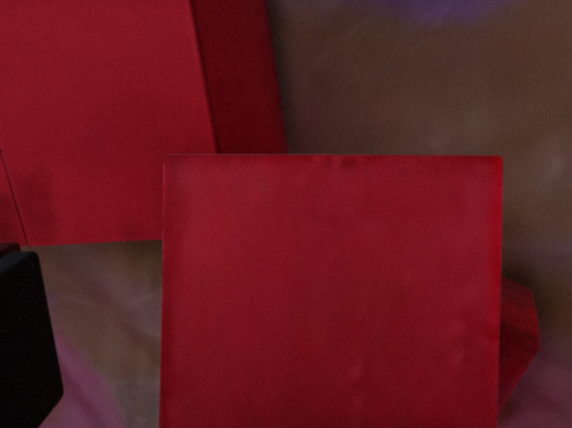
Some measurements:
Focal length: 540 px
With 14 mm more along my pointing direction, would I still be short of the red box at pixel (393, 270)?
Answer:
Yes
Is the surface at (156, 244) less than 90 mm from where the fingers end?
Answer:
No
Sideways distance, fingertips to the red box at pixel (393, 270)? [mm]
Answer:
Right by 12 mm
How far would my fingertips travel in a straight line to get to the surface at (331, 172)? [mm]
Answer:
39 mm
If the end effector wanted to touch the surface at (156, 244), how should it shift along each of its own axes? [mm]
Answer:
Left by 73 mm, down by 38 mm and forward by 147 mm
